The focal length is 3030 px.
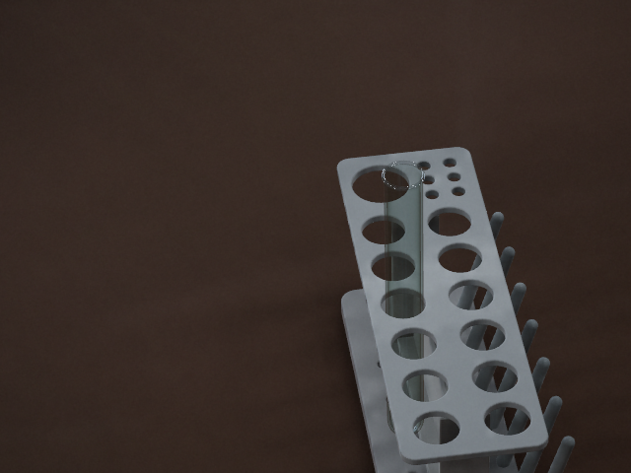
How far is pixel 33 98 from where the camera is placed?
175.3cm

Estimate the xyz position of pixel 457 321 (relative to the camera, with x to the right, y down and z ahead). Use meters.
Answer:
(0.068, 0.041, 1.453)

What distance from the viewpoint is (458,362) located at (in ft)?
4.698

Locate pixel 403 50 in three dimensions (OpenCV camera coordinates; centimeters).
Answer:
(5.2, -10.9, 177.8)

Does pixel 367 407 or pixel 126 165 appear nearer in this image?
pixel 367 407

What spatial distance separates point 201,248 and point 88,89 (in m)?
0.158

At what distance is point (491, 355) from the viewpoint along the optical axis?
1.435 m

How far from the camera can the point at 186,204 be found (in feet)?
5.507

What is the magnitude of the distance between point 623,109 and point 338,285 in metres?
0.219

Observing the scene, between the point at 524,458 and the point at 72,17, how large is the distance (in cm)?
45.1

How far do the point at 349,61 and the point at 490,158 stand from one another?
0.120 meters

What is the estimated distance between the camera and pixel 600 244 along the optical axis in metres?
1.645

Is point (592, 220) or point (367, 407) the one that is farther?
point (592, 220)

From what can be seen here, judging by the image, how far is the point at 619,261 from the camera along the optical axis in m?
1.634

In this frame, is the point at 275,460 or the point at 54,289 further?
the point at 54,289

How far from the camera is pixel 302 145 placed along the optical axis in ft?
5.626

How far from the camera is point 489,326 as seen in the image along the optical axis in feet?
5.243
